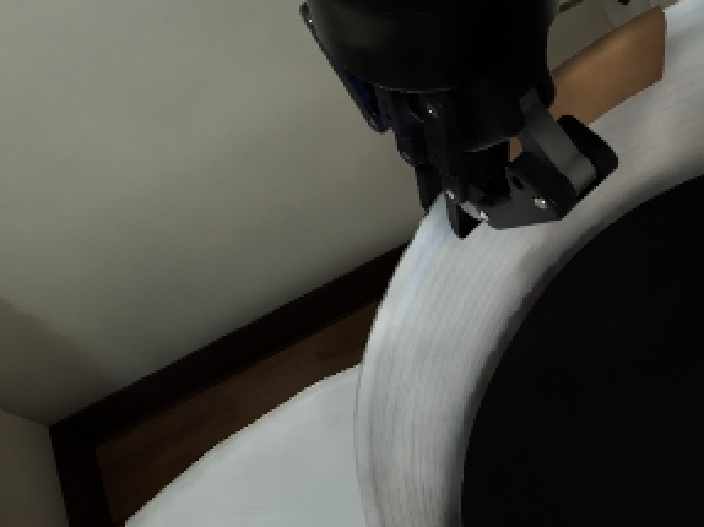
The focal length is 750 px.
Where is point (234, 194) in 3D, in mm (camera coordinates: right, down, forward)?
(-135, -78, 866)

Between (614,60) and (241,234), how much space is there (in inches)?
25.52

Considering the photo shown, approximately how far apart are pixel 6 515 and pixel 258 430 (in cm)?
47.6

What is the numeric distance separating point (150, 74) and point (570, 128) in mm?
531

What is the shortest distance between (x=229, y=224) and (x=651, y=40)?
636mm

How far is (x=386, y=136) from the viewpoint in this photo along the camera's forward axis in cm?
88.6

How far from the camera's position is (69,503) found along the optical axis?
1083 millimetres

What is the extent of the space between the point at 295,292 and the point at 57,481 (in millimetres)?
449

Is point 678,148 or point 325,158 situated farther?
point 325,158

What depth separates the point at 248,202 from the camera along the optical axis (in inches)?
34.92

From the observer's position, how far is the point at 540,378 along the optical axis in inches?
15.28

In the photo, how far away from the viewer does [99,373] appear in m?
1.072

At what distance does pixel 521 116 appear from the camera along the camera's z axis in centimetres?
22.3

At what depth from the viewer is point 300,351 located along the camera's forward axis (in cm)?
119.6

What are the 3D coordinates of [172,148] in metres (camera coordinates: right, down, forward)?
(-0.182, -0.116, 0.769)

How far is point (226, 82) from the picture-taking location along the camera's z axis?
72.7 cm

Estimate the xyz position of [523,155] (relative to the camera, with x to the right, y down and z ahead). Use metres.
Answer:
(0.053, -0.033, 0.234)

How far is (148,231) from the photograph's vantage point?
2.820 feet

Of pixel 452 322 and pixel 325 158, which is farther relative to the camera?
pixel 325 158

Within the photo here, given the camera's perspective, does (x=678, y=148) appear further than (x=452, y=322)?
Yes

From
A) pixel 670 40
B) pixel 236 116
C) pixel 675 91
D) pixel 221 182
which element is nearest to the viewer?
pixel 670 40

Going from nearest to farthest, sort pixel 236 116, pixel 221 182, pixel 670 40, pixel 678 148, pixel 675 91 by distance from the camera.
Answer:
pixel 670 40 → pixel 675 91 → pixel 678 148 → pixel 236 116 → pixel 221 182

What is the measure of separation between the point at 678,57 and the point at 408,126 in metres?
0.160
